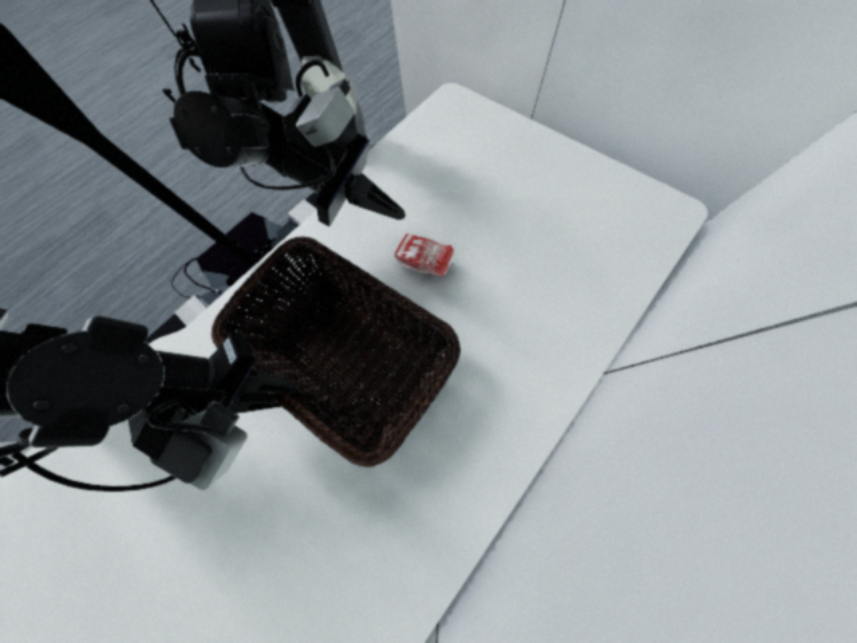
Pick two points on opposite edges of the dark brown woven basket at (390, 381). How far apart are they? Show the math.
True span ≈ 19.0 cm
Edges: (286, 410), (382, 282)
Span in the image = sqrt((382 - 286)^2 + (410 - 282)^2) = 160 px
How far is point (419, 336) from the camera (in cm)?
40.1
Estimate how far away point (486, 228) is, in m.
0.50
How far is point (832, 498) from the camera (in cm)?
11.6
